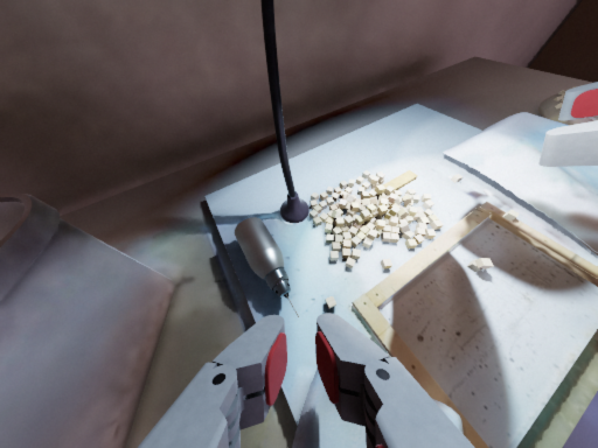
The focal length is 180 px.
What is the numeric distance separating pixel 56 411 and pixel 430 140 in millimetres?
602

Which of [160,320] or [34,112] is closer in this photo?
[160,320]

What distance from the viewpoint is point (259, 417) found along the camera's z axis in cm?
9.5

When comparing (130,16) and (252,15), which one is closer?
(130,16)

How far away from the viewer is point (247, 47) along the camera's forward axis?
1.399ft

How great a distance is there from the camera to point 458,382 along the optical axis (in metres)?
0.169

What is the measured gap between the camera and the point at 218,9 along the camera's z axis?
36.4 centimetres

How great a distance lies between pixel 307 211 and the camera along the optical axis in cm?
28.1

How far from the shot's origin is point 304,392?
0.171m

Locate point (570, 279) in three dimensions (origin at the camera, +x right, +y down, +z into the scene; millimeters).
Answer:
(327, 67, 213)

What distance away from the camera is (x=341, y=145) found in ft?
1.267

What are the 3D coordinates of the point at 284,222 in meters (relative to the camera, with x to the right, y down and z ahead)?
(-0.023, -0.003, 0.282)

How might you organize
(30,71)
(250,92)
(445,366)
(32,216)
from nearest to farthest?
(32,216) < (445,366) < (30,71) < (250,92)

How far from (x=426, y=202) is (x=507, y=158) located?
0.146 m

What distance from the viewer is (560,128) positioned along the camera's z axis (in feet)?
0.586

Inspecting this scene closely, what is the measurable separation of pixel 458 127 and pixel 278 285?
20.39 inches

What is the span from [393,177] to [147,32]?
54.0 centimetres
